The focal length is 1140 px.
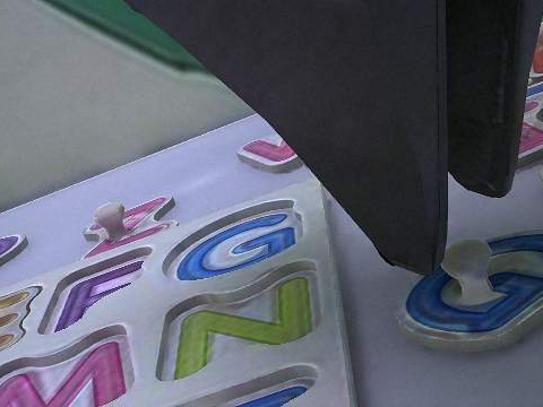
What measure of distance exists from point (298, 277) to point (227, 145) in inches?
6.61

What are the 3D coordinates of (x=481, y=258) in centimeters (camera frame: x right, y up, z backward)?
(4.4, -1.1, -23.8)

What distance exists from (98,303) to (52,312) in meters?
0.023

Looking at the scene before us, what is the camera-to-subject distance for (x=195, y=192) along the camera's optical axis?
0.406 meters

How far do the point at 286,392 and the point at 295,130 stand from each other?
2.14 inches

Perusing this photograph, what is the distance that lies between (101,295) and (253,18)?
0.149 meters

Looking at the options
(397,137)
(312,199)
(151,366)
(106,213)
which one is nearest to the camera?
(397,137)

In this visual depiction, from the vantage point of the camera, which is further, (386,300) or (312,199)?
(312,199)

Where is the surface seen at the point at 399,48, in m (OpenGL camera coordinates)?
(0.022, 0.026, -0.193)

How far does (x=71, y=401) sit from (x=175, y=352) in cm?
2.7

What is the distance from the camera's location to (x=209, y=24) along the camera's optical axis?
0.698ft

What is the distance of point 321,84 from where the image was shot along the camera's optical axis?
0.207 metres

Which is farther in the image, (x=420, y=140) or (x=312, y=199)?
(x=312, y=199)

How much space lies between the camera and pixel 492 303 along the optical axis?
0.238 metres

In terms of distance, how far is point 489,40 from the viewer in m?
0.232

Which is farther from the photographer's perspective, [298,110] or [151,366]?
[151,366]

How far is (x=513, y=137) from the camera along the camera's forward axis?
243 mm

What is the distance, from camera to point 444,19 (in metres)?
0.202

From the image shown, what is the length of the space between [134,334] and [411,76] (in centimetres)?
11.9

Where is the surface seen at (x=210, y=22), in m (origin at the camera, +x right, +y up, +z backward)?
(-0.011, 0.034, -0.212)

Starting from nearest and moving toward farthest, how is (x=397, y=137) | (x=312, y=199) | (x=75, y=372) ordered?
(x=397, y=137) < (x=75, y=372) < (x=312, y=199)

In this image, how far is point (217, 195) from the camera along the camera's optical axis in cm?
39.4

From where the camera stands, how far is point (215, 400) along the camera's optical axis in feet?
0.790
